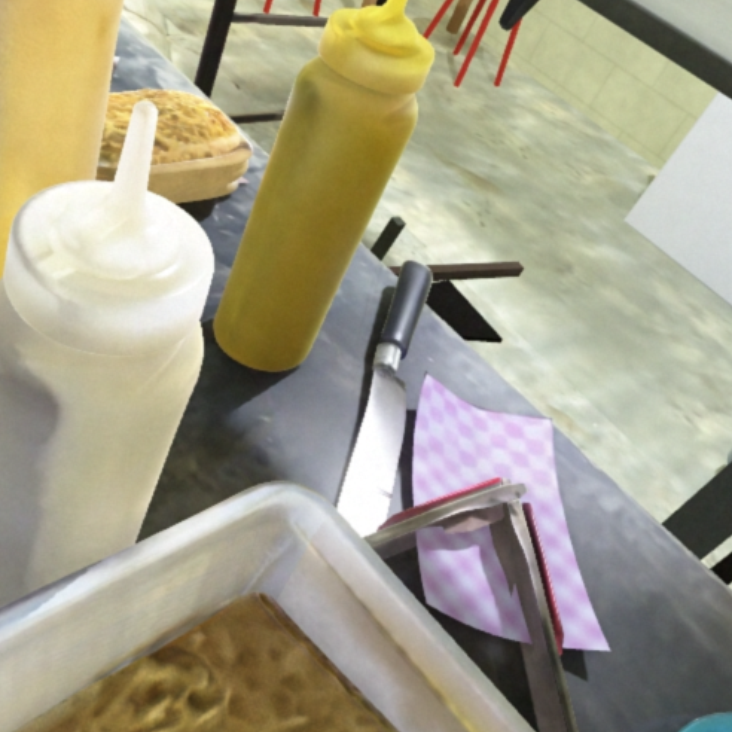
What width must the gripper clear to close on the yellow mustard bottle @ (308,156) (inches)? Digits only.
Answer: 2.4
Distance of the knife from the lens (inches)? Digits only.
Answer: 18.3
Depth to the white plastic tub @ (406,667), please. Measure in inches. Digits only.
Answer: 11.3
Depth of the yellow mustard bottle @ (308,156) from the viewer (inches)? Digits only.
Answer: 15.6
